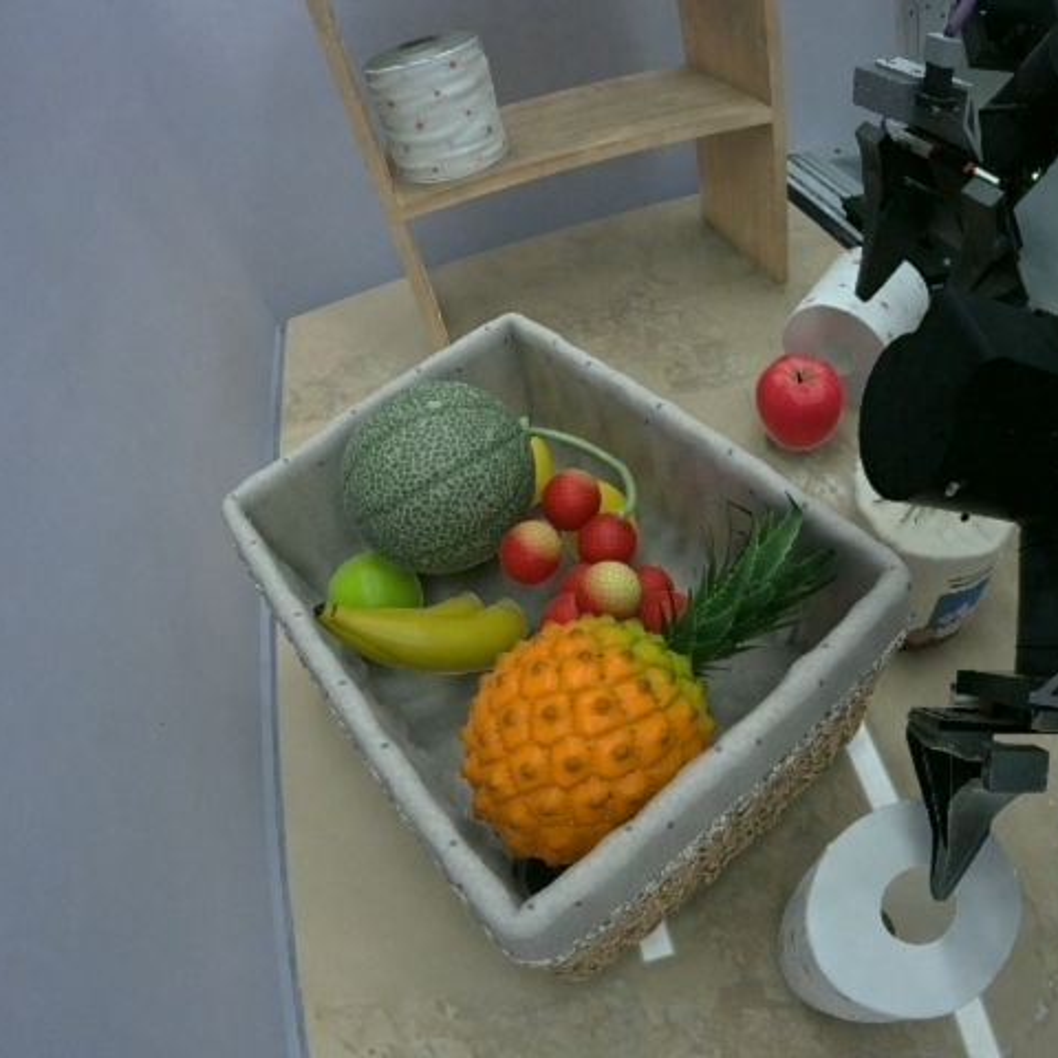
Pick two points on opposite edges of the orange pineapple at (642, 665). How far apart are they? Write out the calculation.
Actual size: about 21.0 cm
Opposite edges: (476, 818), (802, 520)
Size in the image = sqrt((802 - 476)^2 + (818 - 520)^2) = 442 px
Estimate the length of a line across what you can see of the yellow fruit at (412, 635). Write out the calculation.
Actual size: about 10.9 cm
Opposite edges: (341, 641), (526, 627)
Size in the image = sqrt((526 - 341)^2 + (641 - 627)^2) = 186 px
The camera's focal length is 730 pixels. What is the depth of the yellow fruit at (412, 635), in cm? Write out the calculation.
Distance from the camera = focal length * actual size / size in the image = 730 * 10.9 / 186 = 42.8 cm
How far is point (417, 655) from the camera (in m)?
0.40
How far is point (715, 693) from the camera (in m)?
0.42
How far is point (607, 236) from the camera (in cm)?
89.4
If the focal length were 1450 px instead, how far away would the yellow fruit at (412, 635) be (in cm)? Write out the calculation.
Distance from the camera = focal length * actual size / size in the image = 1450 * 10.9 / 186 = 85.0 cm
